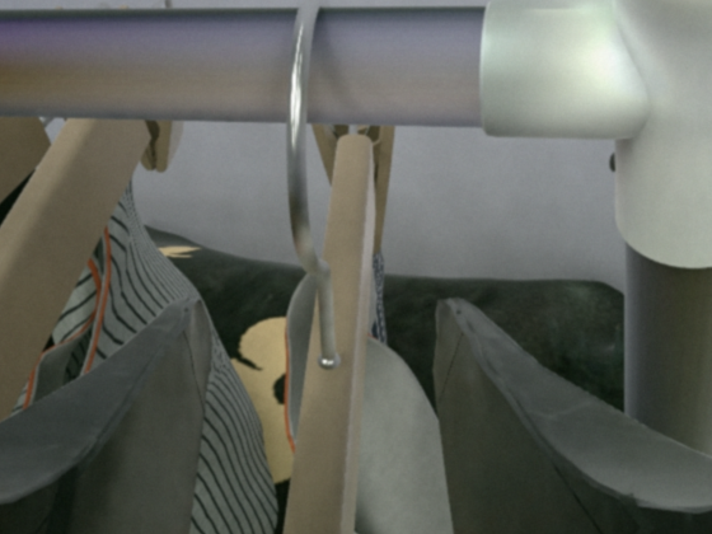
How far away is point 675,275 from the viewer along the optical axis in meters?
0.158

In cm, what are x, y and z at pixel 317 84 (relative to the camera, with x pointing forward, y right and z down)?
(14.5, -0.6, -2.8)

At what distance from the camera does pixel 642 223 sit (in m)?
0.152

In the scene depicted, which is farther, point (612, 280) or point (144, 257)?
point (612, 280)

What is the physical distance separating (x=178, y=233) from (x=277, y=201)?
0.116 metres

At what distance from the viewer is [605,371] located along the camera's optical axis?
0.506 meters

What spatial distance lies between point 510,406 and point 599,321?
1.628ft

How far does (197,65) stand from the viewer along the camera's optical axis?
0.148m

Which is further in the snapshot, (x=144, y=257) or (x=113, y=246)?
(x=144, y=257)

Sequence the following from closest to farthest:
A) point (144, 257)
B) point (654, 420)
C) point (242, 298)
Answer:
point (654, 420)
point (144, 257)
point (242, 298)

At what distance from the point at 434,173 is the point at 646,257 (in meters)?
0.434

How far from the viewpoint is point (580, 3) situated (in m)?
0.137

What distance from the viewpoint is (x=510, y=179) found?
57.1 cm

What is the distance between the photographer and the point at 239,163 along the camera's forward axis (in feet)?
2.145

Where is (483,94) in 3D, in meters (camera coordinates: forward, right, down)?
(0.138, 0.019, -0.025)

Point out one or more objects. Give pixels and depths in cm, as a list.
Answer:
- wooden hanger (355, 235): 22.6 cm

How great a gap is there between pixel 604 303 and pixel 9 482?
54.9 cm

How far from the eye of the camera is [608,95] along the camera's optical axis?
134 millimetres
